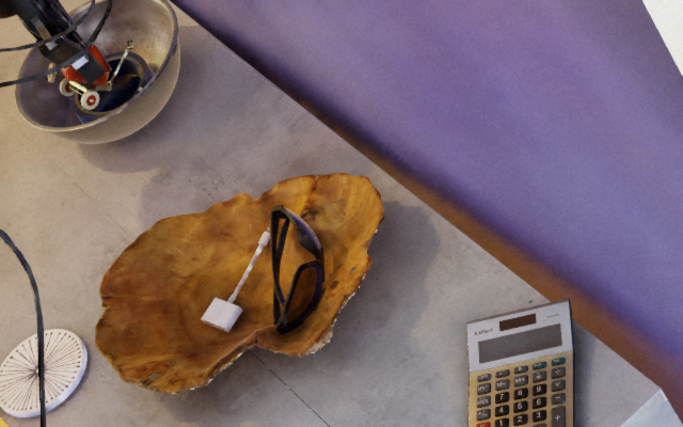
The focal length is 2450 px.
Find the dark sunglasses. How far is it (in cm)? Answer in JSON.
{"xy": [300, 288], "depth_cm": 230.3}
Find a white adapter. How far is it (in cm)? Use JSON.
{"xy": [225, 316], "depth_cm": 237.8}
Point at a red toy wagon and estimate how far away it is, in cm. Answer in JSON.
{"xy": [92, 97], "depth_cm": 257.1}
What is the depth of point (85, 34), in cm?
271.5
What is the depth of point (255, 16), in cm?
251.4
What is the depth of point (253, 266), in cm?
241.9
